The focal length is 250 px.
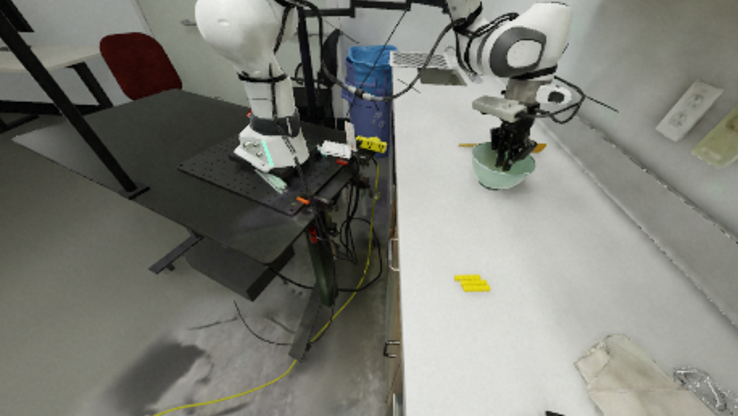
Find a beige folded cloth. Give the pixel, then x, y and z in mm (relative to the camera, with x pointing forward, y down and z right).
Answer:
(634, 403), at (346, 273, 370)

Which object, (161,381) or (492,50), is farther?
(161,381)

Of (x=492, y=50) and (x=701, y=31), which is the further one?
(x=701, y=31)

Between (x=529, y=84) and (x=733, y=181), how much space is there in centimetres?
42.8

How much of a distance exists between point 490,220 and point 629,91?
562 mm

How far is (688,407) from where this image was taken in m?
0.346

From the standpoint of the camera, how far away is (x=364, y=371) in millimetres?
1148

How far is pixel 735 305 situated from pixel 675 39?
60.1cm

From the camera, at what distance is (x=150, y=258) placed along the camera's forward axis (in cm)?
156.3

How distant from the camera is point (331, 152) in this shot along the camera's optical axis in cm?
79.8

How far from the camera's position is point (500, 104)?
0.555 meters

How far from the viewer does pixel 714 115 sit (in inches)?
20.27

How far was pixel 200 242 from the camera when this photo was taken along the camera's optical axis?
1.501 metres

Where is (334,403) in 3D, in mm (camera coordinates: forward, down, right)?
(1061, 824, -145)

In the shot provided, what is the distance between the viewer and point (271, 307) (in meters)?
1.357

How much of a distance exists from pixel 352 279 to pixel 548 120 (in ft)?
4.033

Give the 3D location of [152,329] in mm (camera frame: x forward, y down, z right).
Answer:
(1264, 604, -1073)

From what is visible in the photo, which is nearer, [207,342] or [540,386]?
[540,386]
